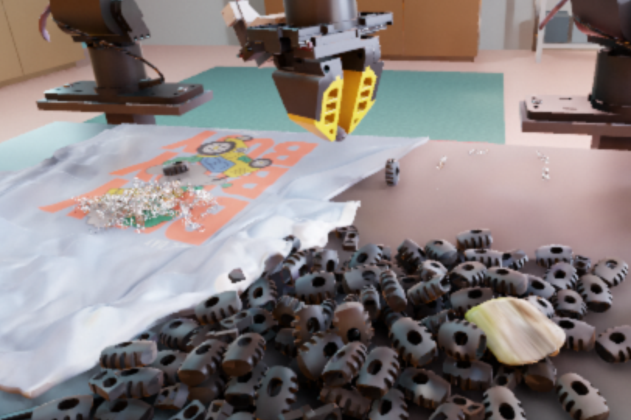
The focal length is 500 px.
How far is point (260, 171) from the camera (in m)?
0.431
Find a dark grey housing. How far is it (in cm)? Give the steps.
Position in the image: (300, 268)
Edge pixels: (281, 279), (312, 255)
Size in pixels = sqrt((312 - 281)**2 + (279 - 255)**2) = 39 px
Physical size ~ 2.1 cm
Distance from the camera = focal length * physical size / size in pixels = 500 * 2.1 / 39 = 26.9 cm
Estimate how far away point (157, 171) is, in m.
0.437
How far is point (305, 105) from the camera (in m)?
0.390
